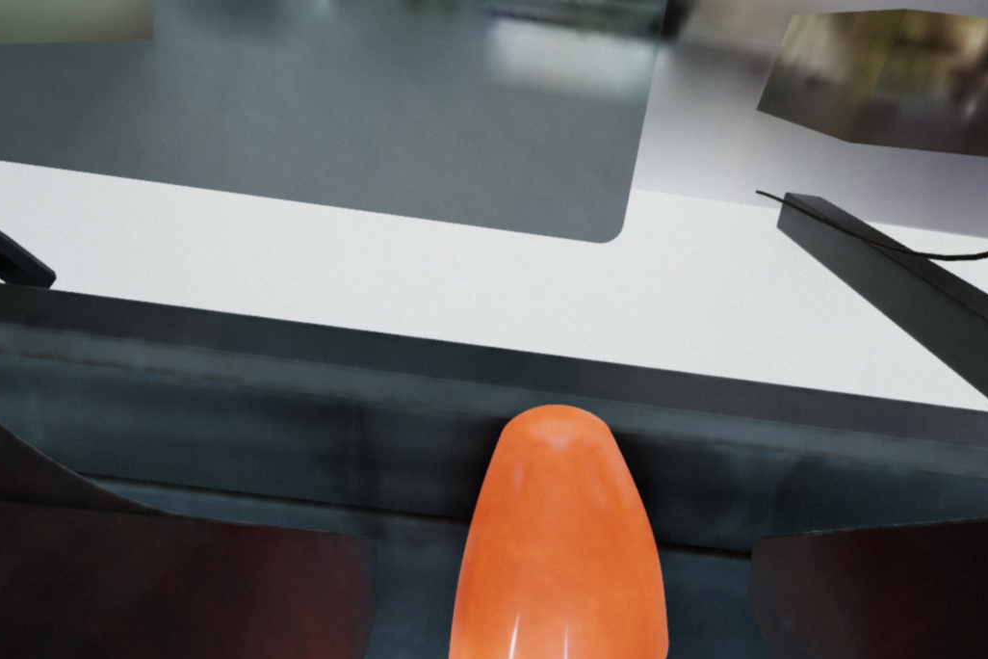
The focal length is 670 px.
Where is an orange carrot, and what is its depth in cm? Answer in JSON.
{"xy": [578, 611], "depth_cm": 8.5}
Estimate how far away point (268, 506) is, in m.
0.113
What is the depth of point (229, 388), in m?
0.107
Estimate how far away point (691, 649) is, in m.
0.123
